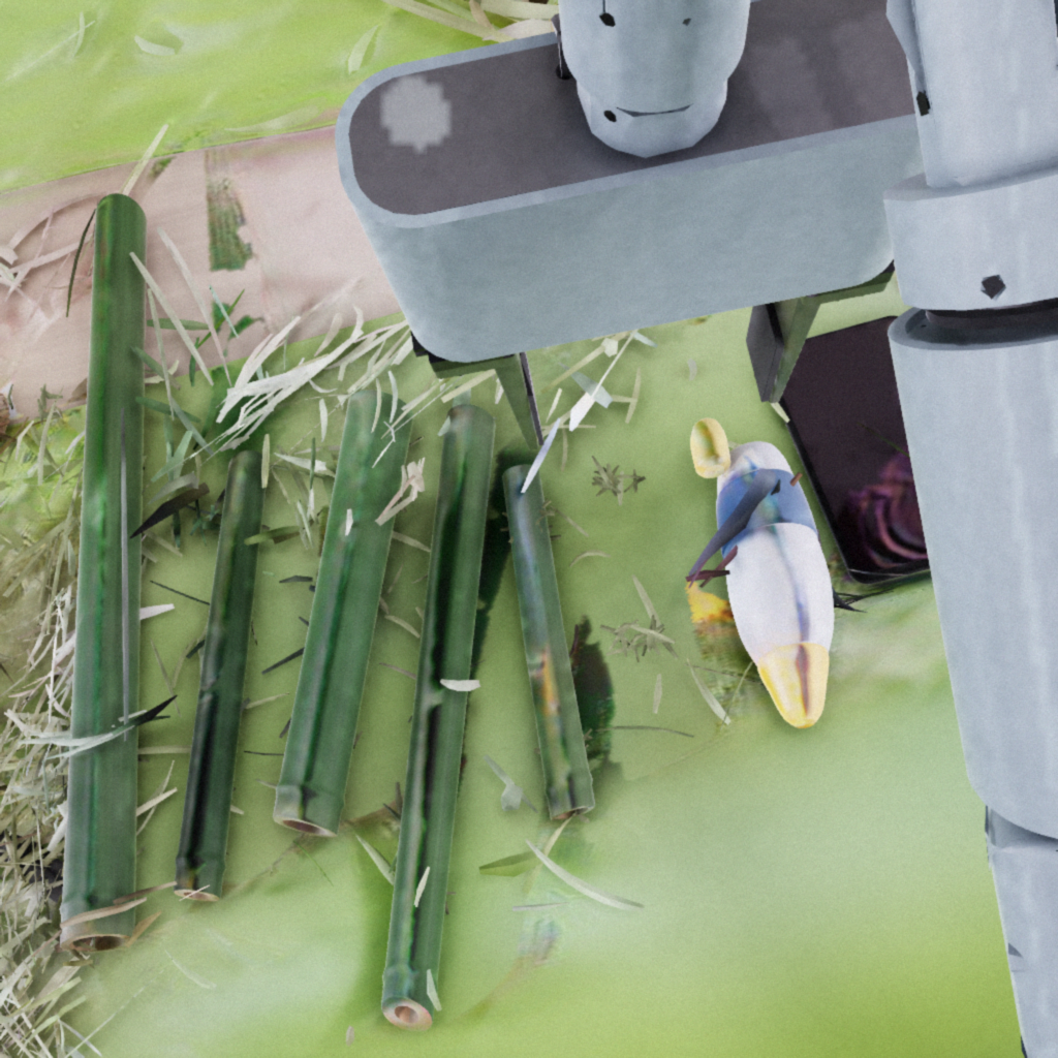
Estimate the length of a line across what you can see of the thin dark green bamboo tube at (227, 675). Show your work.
Real span ≈ 2.2 cm
Edge pixels: (201, 672), (245, 678)
Span in the image = √((245 − 201)² + (678 − 672)²) = 44 px
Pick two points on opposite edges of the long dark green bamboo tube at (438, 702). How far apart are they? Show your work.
Real span ≈ 31.8 cm
Edge pixels: (405, 1029), (469, 404)
Span in the image = √((469 − 405)² + (1029 − 404)²) = 628 px
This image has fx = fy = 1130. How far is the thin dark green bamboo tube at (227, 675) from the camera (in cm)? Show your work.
Distance from the camera = focal length × real span ÷ span in the image = 1130 × 2.2 ÷ 44 = 56.5 cm
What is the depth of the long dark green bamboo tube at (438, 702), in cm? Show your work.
Distance from the camera = focal length × real span ÷ span in the image = 1130 × 31.8 ÷ 628 = 57.2 cm
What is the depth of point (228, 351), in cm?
71.9
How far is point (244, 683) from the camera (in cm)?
58.5
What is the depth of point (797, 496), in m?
0.558
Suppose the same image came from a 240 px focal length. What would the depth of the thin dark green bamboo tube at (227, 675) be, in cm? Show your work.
Distance from the camera = focal length × real span ÷ span in the image = 240 × 2.2 ÷ 44 = 12.0 cm
